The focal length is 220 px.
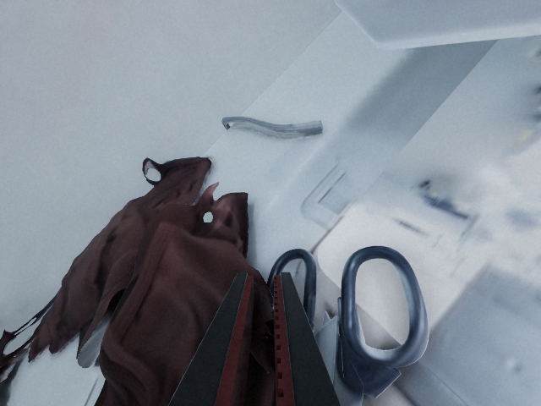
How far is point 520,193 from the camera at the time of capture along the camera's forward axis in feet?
0.289

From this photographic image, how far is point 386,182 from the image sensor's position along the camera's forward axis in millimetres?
123

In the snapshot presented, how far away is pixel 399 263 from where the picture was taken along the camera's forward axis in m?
0.086

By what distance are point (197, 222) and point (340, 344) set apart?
0.346ft

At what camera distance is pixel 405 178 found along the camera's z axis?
4.65 inches

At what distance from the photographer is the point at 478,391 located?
6.7cm

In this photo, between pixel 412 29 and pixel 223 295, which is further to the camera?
pixel 223 295

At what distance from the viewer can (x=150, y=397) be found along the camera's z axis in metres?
0.094

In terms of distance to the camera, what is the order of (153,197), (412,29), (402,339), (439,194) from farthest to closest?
1. (153,197)
2. (439,194)
3. (402,339)
4. (412,29)

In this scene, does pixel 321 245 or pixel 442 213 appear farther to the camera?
pixel 321 245

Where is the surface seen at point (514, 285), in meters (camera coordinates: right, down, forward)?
(0.083, 0.028, 0.075)

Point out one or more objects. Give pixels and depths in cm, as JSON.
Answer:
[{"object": "grey curved rod", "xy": [303, 128], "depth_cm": 18.5}, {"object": "dark handled scissors", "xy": [367, 371], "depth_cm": 7.9}]

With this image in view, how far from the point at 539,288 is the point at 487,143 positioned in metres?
0.068

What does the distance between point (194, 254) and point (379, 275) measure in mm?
96

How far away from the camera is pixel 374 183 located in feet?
0.415

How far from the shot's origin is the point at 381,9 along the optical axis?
0.091ft

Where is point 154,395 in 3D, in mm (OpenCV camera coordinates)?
(-49, 82, 93)

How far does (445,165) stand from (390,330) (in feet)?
0.274
